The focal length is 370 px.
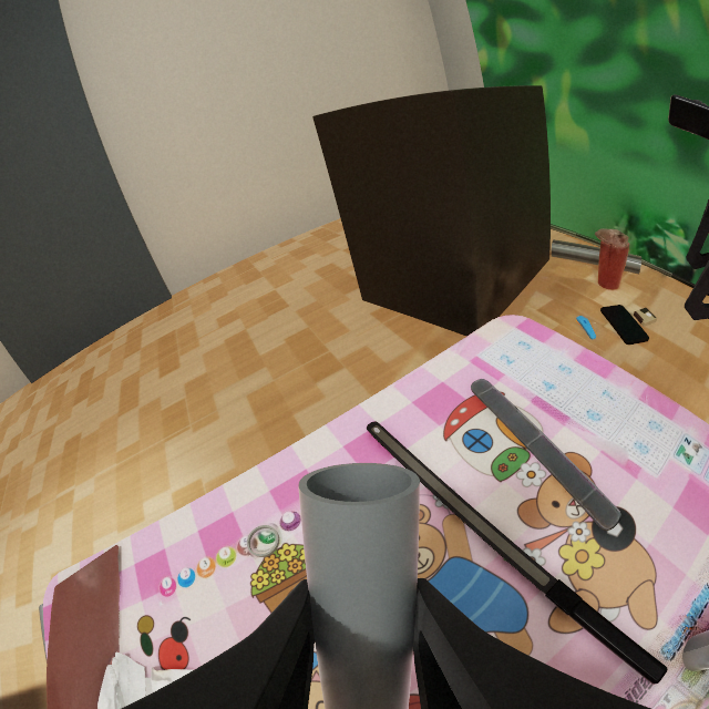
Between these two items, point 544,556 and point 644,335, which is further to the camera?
point 644,335

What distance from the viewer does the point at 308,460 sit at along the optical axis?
0.31 metres

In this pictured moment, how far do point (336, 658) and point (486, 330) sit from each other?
0.36 m

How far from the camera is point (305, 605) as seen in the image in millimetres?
66

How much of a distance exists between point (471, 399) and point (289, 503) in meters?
0.18

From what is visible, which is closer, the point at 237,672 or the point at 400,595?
the point at 237,672

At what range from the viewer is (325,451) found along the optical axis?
0.31 m

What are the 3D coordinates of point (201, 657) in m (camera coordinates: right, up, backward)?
(-0.109, -0.215, -0.181)

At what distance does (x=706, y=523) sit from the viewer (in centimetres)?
15.7

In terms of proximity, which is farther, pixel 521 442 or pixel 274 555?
pixel 521 442

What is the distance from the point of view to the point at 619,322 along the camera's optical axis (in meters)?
0.74

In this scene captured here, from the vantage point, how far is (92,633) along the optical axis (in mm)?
191

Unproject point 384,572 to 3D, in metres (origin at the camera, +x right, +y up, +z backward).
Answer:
(0.006, -0.045, -0.066)

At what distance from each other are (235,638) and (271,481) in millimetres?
139

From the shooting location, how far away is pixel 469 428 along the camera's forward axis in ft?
0.96

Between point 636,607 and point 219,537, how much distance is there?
312 millimetres

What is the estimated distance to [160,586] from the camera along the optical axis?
0.754 ft
